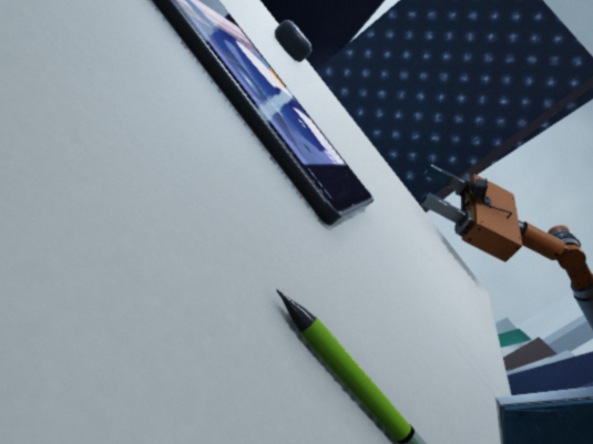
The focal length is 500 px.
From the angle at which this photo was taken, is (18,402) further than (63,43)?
No

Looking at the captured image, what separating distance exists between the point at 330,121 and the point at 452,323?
0.341m

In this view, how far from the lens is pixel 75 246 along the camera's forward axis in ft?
0.427

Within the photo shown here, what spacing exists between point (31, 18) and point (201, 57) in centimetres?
15.1

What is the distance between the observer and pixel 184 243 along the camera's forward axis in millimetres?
173

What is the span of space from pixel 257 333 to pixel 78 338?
0.234 feet

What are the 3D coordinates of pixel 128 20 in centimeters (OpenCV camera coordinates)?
(-9.2, -11.1, 27.9)

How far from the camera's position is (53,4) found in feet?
0.706

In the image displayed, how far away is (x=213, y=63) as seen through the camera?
332mm

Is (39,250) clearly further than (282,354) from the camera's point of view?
No

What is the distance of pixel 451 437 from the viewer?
10.14 inches

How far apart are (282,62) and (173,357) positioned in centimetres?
59.4

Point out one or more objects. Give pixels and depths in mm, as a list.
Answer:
- green writing utensil (328, 344): 194 mm
- tablet (307, 157): 358 mm

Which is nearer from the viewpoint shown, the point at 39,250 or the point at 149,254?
the point at 39,250

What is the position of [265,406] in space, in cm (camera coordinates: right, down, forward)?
(-0.9, 5.6, 14.9)

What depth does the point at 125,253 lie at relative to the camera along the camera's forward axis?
5.68 inches

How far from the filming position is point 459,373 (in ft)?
1.170

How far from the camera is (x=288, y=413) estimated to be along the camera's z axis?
0.156m
